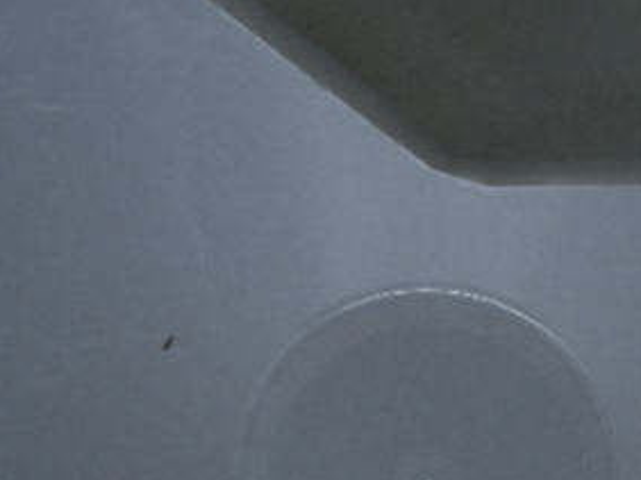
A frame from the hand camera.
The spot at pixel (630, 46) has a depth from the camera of 21 mm.
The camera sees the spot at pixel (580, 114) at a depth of 21 mm.
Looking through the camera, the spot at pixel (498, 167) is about 21 mm away.
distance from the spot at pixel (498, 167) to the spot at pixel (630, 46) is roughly 3 mm
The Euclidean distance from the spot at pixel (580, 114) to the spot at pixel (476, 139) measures 2 mm.
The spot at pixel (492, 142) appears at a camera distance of 21 mm.
